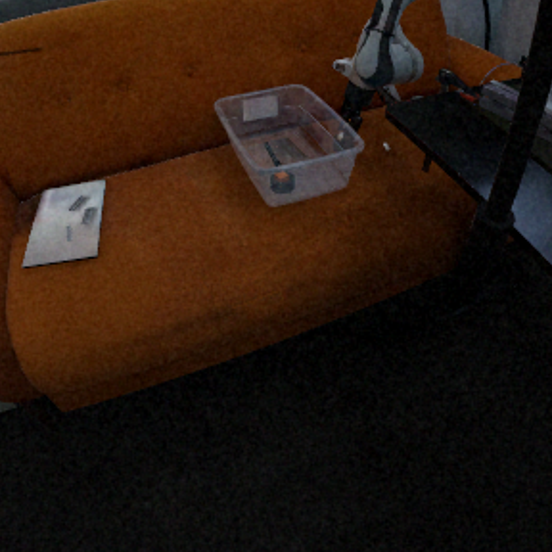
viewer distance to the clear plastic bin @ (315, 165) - 1029 mm
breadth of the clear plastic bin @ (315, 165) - 270 mm
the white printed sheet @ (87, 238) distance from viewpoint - 1018 mm
